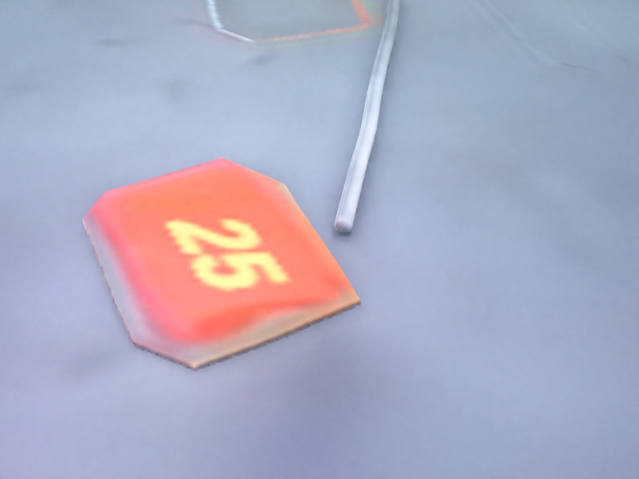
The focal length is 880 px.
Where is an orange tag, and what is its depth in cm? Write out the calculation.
Location: (179, 259)
Endpoints: (110, 295), (308, 220)
Span in pixels = sqrt((308 - 110)^2 + (295 - 220)^2) = 212 px
Actual span ≈ 5.7 cm
Distance from the camera = focal length * actual span / span in pixels = 880 * 5.7 / 212 = 23.7 cm
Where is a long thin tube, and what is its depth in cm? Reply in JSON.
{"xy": [385, 50], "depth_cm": 30.3}
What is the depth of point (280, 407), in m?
0.187
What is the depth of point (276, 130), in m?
0.272
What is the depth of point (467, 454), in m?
0.177
